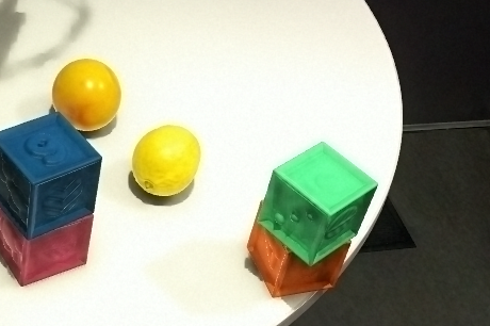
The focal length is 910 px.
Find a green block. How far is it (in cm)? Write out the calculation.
Location: (312, 209)
Endpoints: (283, 243), (347, 159)
Span in pixels = √((347 - 283)² + (243 - 159)²) = 106 px
Actual span ≈ 7.5 cm
Distance from the camera = focal length · actual span / span in pixels = 910 · 7.5 / 106 = 64.4 cm
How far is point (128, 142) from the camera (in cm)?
78.6
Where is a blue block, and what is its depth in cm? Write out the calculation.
Location: (25, 157)
Endpoints: (23, 122), (66, 224)
Span in pixels = √((66 - 23)² + (224 - 122)²) = 111 px
Actual span ≈ 7.5 cm
Distance from the camera = focal length · actual span / span in pixels = 910 · 7.5 / 111 = 61.5 cm
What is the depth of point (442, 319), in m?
1.740
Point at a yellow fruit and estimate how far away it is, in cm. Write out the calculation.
Location: (180, 149)
Endpoints: (140, 185), (192, 133)
Span in pixels = √((192 - 140)² + (185 - 133)²) = 74 px
Actual span ≈ 5.9 cm
Distance from the camera = focal length · actual span / span in pixels = 910 · 5.9 / 74 = 72.6 cm
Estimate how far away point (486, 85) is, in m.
2.132
